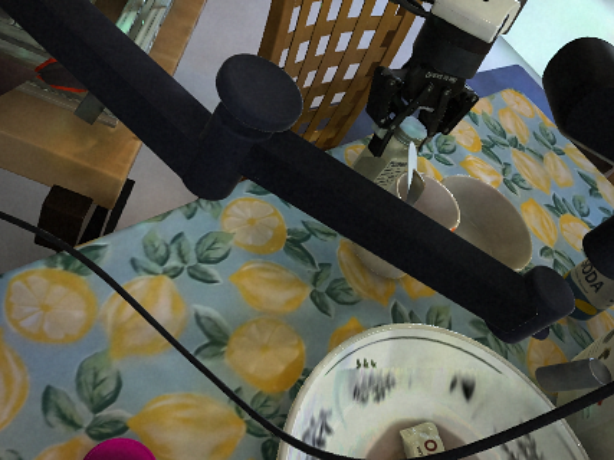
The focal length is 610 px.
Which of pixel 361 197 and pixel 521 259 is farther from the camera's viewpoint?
pixel 521 259

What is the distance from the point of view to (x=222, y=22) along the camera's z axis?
2181mm

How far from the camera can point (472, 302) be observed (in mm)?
306

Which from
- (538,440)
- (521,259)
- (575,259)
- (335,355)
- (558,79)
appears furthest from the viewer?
(575,259)

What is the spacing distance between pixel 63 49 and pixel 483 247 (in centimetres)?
62.8

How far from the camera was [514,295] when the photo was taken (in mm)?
301

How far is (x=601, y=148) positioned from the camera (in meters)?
0.227

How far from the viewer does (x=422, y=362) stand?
1.959 ft

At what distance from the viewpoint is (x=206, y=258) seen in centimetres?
61.2

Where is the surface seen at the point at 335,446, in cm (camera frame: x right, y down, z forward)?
(2.5, 18.5, 52.6)

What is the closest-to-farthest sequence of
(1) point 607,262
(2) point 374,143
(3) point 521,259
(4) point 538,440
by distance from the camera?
1. (1) point 607,262
2. (4) point 538,440
3. (2) point 374,143
4. (3) point 521,259

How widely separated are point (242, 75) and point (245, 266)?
1.269 ft

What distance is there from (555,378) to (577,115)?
0.385 ft

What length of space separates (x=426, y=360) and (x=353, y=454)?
0.121m

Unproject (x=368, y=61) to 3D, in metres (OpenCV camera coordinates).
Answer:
(0.114, -0.312, 1.136)

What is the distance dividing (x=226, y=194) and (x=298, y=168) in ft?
0.146

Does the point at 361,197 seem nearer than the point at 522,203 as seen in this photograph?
Yes

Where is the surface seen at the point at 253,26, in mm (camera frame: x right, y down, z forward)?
(-195, -745, 2253)

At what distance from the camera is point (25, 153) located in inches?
21.61

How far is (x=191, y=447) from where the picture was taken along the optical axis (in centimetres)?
49.5

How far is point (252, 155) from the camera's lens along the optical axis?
275mm

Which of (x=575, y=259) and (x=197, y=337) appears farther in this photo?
(x=575, y=259)

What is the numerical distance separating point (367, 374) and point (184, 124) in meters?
0.352
